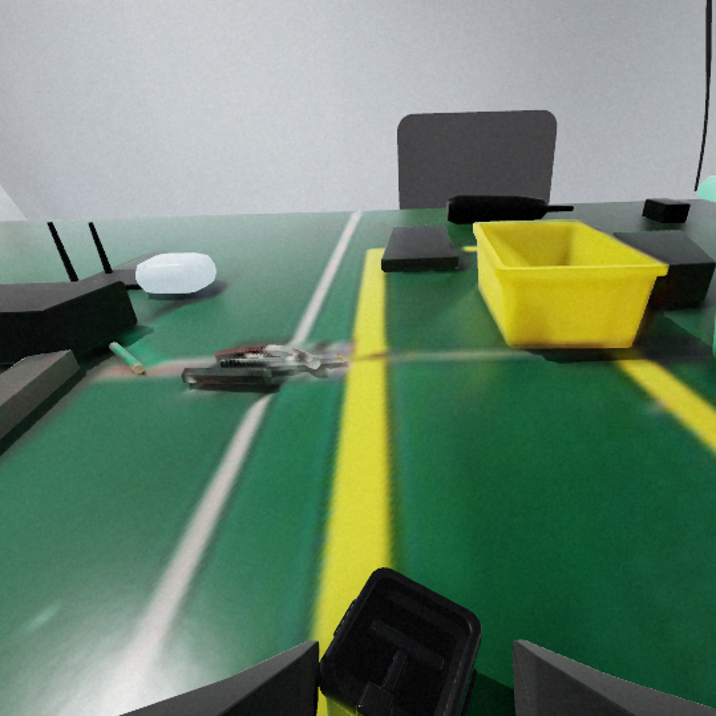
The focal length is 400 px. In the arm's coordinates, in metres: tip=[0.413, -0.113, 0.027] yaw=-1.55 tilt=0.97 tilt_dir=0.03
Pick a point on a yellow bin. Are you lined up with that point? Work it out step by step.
Yellow bin: pixel (590, 295)
Spot straight below the gripper: (417, 699)
Gap right in the image ≈ 0.113 m
Gap up in the image ≈ 0.189 m
Image right, in the arm's axes = (cos(yaw), sin(yaw)) = (cos(-1.55), sin(-1.55)) = (0.021, -1.000)
Image up, in the arm's axes = (-sin(yaw), cos(yaw)) = (1.000, 0.021)
Move = gap right × image right + gap up × image up = 0.113 × (0.021, -1.000) + 0.189 × (1.000, 0.021) = (0.191, -0.109) m
Goal = tip + move = (0.413, -0.113) + (0.191, -0.109) = (0.604, -0.222) m
Distance to move = √(0.191² + (-0.109)²) = 0.220 m
Lined up (within 0.02 m)? 0.220 ≥ 0.02, so no
